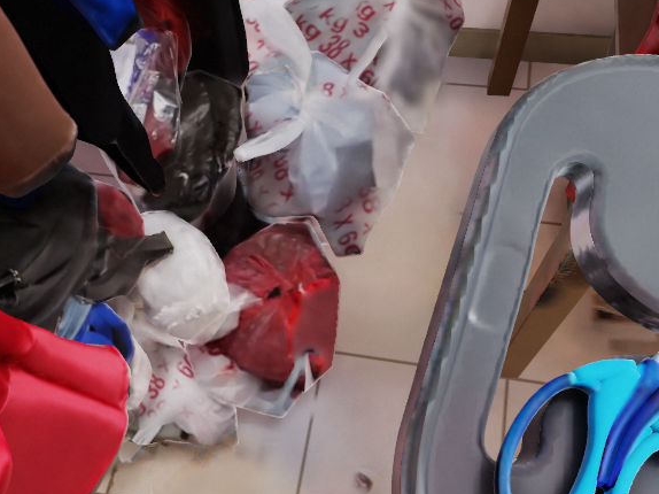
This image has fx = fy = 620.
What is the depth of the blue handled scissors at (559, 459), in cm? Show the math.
Actual size ≈ 5.1 cm
Endpoints: (495, 459), (646, 459)
Size in the image = 646 - 495 = 151 px
Distance from the camera = focal length * actual size / size in the image = 620 * 5.1 / 151 = 20.9 cm
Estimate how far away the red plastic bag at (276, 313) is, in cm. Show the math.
Actual size ≈ 35.3 cm
Endpoints: (235, 405), (314, 232)
Size in the image = sqrt((314 - 235)^2 + (405 - 232)^2) = 190 px
Distance from the camera = focal length * actual size / size in the image = 620 * 35.3 / 190 = 115.2 cm
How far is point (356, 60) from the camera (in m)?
1.060
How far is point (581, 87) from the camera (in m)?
0.295
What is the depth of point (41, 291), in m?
0.728
